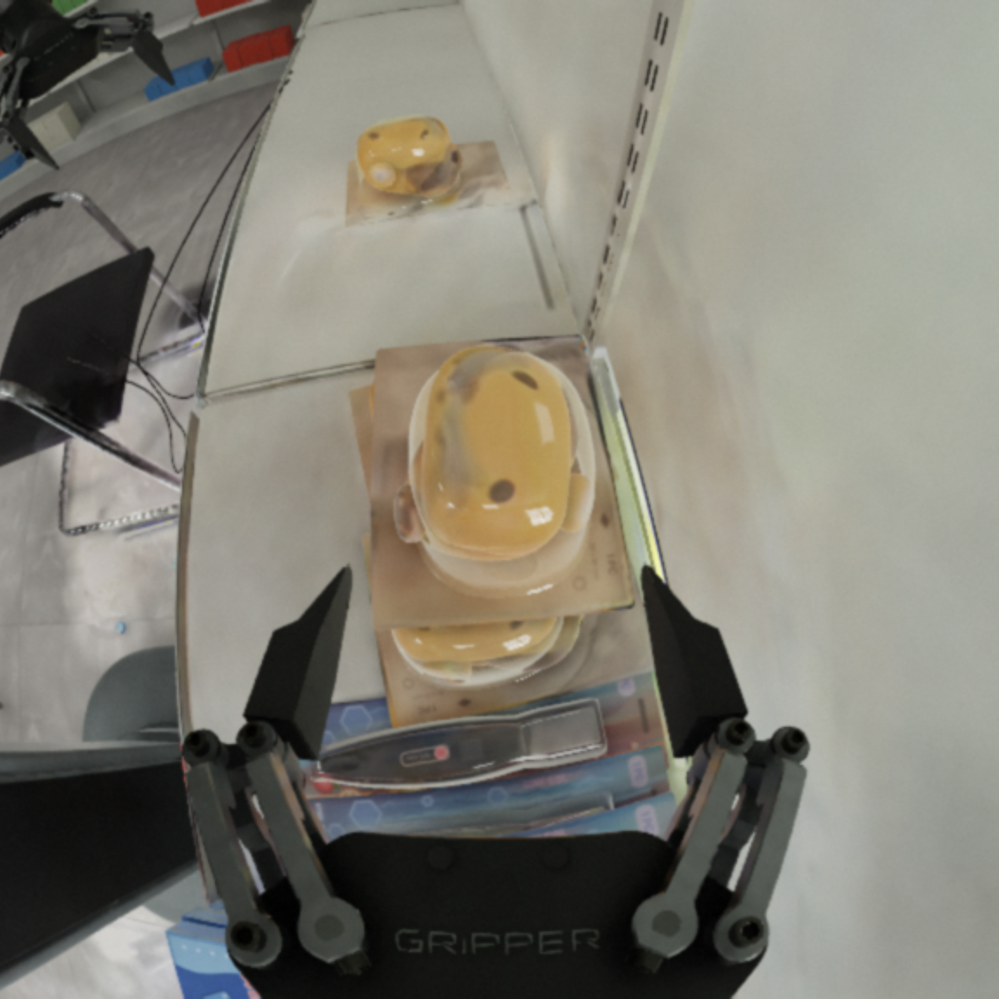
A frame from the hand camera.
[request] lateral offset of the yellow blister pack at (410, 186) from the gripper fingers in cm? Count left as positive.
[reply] +7.7
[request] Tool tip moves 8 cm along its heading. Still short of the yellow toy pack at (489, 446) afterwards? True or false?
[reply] False.
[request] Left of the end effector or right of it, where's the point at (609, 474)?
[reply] right
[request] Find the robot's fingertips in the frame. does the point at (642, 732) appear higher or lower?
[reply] Lower.
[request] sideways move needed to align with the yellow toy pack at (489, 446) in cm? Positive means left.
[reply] +0.2
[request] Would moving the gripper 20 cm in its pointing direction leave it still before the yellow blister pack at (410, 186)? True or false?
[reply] True.
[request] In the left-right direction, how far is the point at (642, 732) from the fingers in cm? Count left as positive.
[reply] -8.7
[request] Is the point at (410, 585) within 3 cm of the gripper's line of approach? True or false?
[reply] False.
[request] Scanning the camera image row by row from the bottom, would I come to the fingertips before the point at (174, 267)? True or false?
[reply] True.
